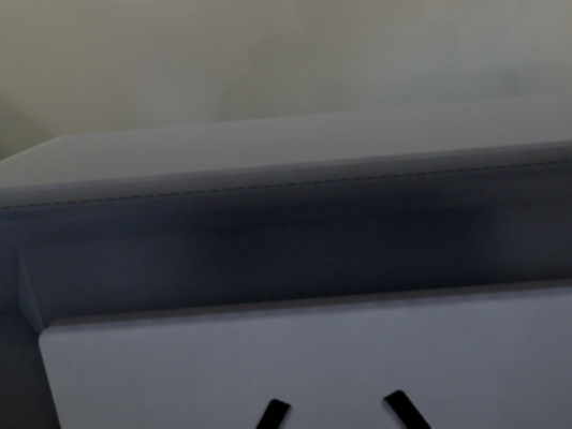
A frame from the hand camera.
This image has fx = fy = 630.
Find the real distance, not the image one, between the surface at <389, 114> and the surface at <101, 381>. Measure in centimetres. Format: JSON
=> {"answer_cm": 5.0}
I need to know: is the surface at <389, 114> nearer the camera than the surface at <15, 182> is? Format: JSON
=> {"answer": false}
Now find how far the surface at <553, 118> is from the surface at <418, 118>. Measure in centimetres. Format: JSON
=> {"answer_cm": 1.6}
Please estimate how far the surface at <15, 182> lies from the surface at <117, 309>. Measure in centimetres. Format: JSON
=> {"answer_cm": 1.7}
